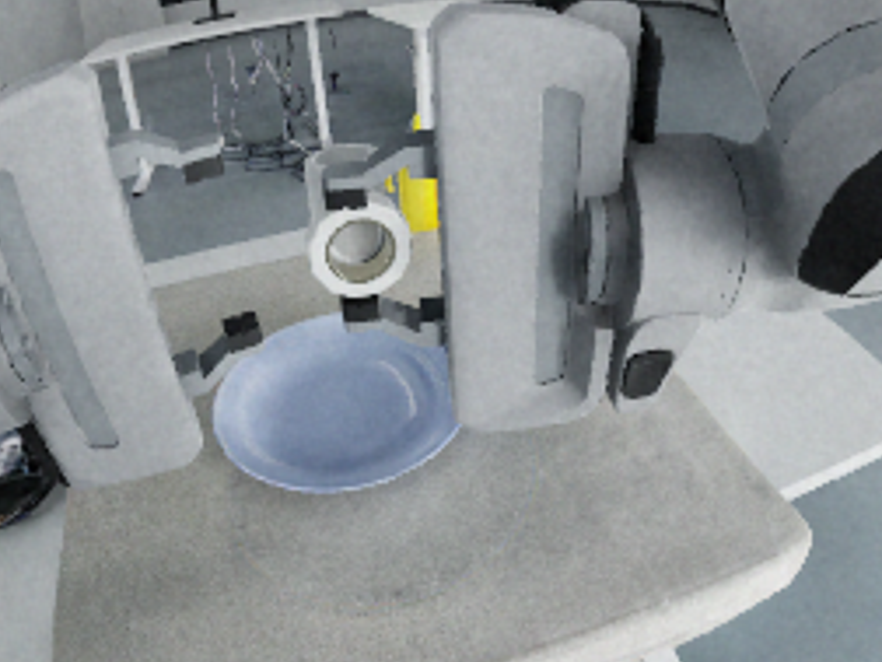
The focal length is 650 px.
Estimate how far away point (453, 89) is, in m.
0.219
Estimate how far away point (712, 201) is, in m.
0.248
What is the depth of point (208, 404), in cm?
49.2
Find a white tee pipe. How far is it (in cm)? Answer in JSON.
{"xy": [341, 246], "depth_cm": 28.4}
